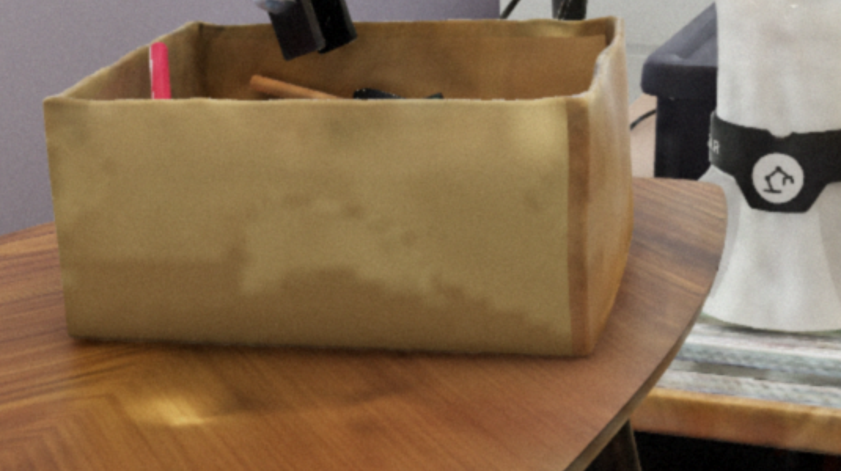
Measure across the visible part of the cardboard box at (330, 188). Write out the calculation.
Real size: about 24.4 cm
Edges: (52, 192), (631, 185)
Apparent size = sqrt((631 - 52)^2 + (192 - 185)^2) = 579 px
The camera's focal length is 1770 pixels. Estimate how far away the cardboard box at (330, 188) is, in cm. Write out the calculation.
Depth = focal length * real size / apparent size = 1770 * 24.4 / 579 = 74.6 cm
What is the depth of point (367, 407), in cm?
67.6
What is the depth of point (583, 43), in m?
0.883
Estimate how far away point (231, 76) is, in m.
0.925
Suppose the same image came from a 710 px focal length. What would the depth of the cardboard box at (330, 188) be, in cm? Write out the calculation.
Depth = focal length * real size / apparent size = 710 * 24.4 / 579 = 29.9 cm
